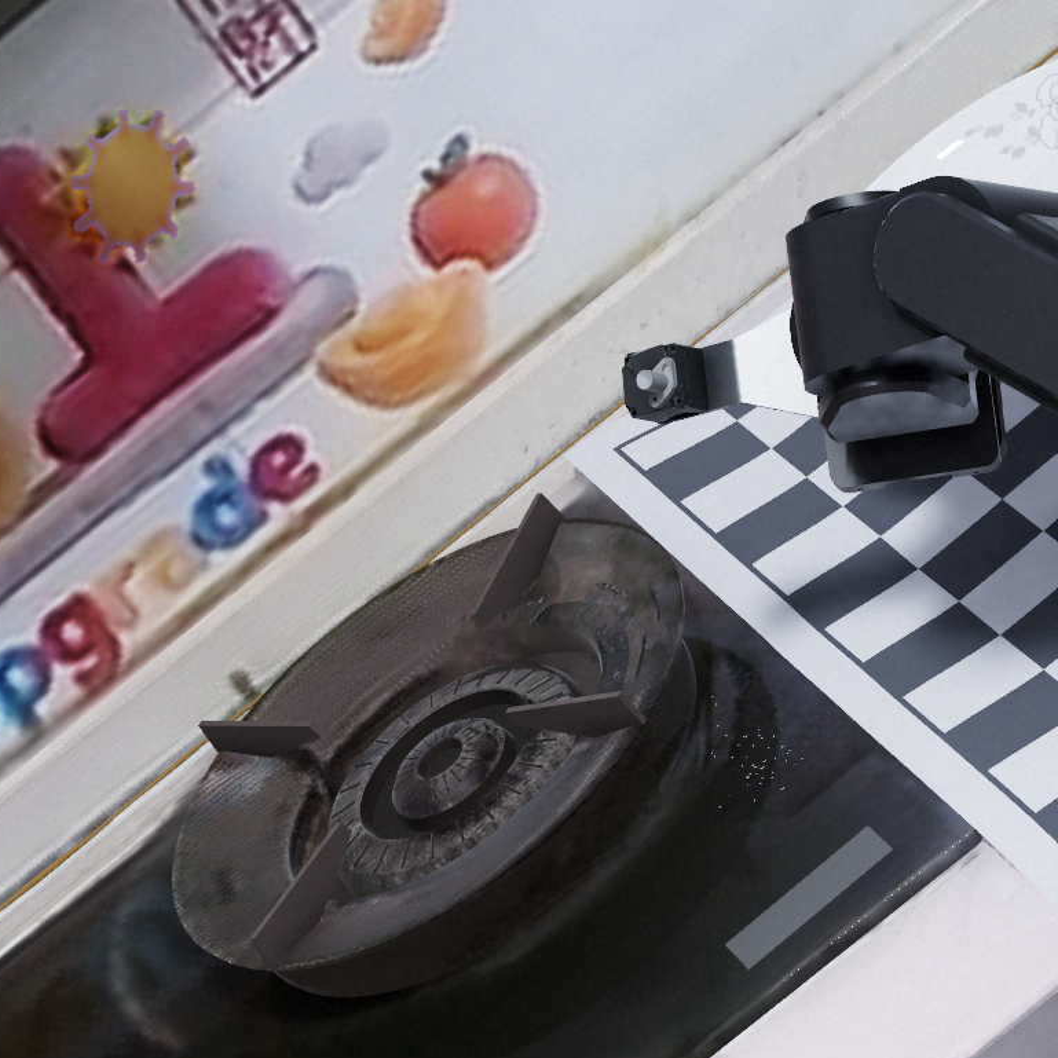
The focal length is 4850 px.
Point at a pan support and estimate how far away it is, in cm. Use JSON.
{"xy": [438, 630], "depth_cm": 211.9}
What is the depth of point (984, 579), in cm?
196.4
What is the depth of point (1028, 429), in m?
2.025
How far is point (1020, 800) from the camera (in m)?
1.832
